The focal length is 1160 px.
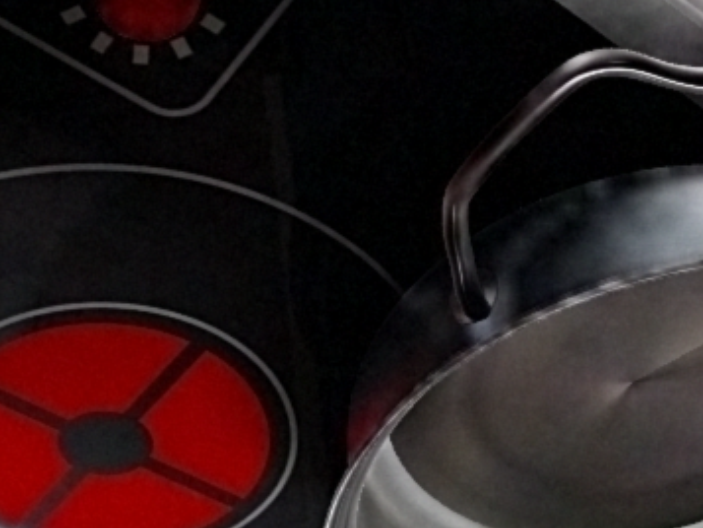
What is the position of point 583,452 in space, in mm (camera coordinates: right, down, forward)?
(36, 29, 191)

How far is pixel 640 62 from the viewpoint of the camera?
0.384 ft

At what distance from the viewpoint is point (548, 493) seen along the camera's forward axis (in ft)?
0.644

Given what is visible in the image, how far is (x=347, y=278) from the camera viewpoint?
0.163 metres

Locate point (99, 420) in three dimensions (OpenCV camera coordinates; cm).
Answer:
(-3.9, 2.4, 17.6)

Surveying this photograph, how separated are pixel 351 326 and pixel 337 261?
12 millimetres

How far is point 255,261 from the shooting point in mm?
159

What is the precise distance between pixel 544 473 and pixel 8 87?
106 mm

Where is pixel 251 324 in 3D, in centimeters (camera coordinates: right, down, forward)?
(-1.4, 0.9, 16.7)

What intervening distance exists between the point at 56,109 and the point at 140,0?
2.0 centimetres

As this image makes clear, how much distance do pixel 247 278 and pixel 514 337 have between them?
0.132ft

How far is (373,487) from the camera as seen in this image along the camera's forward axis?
18.5 cm

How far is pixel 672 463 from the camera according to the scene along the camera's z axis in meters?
0.194

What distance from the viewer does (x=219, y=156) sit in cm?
14.7

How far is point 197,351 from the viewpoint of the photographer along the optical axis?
0.555ft

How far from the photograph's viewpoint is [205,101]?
14.2 centimetres

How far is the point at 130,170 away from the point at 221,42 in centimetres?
2.2

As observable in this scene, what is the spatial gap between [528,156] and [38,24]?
6.5 cm
